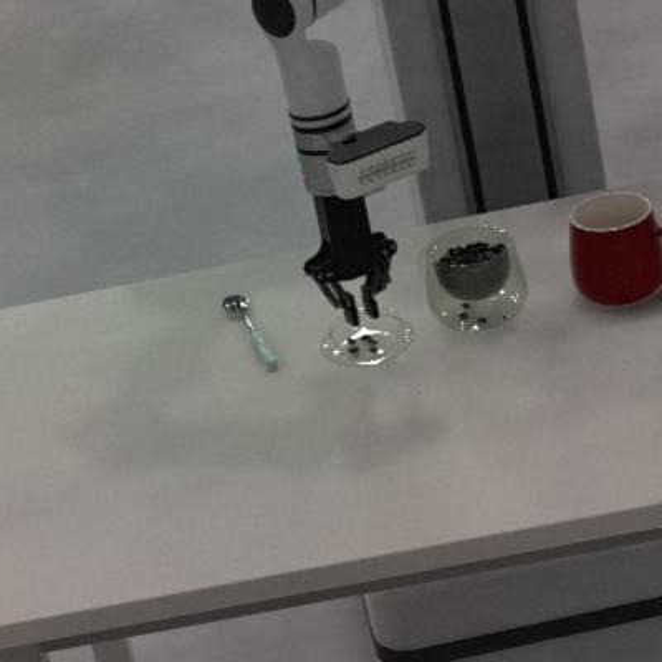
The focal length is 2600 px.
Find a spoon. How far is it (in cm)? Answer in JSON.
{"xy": [270, 359], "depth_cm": 253.9}
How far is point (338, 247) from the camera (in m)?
2.447
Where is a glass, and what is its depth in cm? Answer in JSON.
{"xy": [497, 288], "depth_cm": 248.1}
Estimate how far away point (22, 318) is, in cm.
275.5
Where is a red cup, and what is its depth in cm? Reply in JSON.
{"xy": [619, 229], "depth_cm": 245.3}
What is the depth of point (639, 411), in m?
2.328
